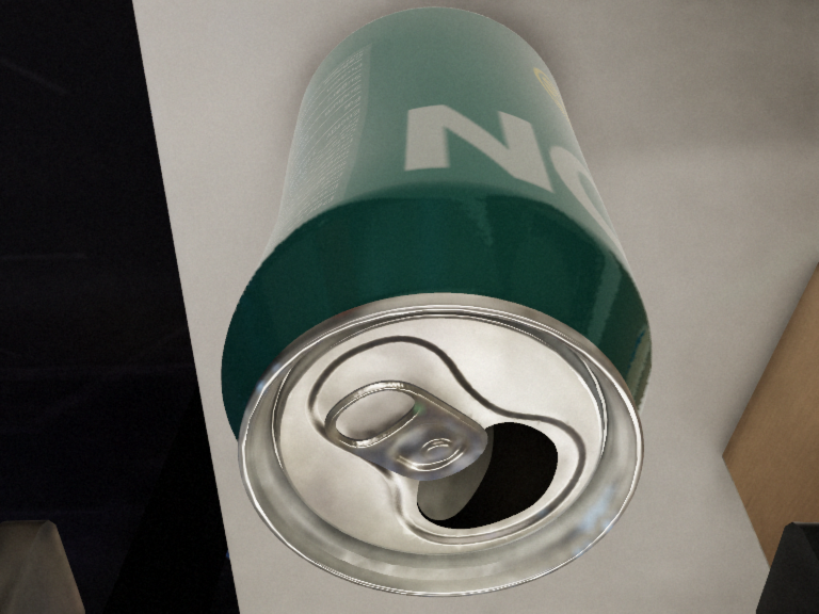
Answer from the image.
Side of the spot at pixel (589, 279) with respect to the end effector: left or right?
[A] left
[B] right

B

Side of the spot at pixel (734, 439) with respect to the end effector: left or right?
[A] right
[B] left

A

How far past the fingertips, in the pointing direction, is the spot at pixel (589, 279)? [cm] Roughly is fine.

1 cm.

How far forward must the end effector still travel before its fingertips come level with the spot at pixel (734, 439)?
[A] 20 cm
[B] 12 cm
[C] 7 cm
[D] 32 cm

B

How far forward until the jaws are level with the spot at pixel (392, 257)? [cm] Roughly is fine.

1 cm.

